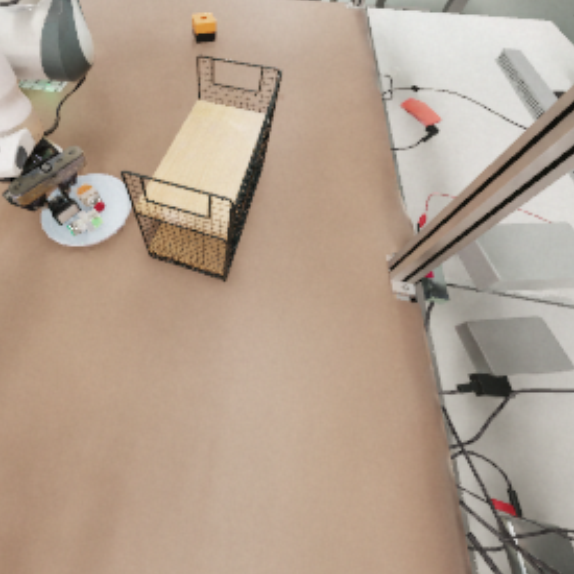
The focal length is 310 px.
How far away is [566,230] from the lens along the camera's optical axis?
0.73 metres

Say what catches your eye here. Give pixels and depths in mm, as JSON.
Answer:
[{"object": "wooden wire shelf", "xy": [207, 159], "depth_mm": 475}]

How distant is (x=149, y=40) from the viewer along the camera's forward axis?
80.3cm

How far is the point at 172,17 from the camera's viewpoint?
0.88 metres

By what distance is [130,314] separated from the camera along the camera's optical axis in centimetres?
51.6

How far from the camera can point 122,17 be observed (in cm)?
82.8

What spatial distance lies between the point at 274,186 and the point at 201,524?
0.57 m

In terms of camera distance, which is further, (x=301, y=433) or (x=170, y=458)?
(x=301, y=433)

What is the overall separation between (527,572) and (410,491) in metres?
0.12

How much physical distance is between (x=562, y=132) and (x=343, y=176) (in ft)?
1.42

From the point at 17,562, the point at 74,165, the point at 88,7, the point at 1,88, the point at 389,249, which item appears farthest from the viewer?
the point at 88,7

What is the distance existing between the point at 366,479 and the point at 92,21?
1482 millimetres

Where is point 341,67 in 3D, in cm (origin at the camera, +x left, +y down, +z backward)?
(-16.1, -71.6, -90.9)

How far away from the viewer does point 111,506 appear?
1.447ft

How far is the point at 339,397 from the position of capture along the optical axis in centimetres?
56.3

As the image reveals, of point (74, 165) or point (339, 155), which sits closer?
point (74, 165)

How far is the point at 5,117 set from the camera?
0.911ft

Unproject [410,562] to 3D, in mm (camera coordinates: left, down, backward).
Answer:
(-117, 299, -520)
